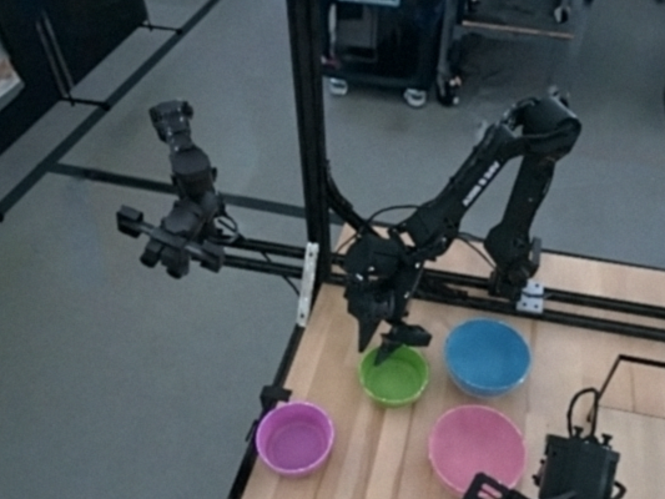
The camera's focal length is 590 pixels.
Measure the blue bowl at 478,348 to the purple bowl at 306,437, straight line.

13.6 inches.

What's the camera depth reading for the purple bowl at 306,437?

38.0 inches.

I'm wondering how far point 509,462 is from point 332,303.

17.7 inches.

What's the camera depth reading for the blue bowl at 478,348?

41.7 inches.

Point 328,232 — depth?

44.0 inches.

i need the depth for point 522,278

41.3 inches.

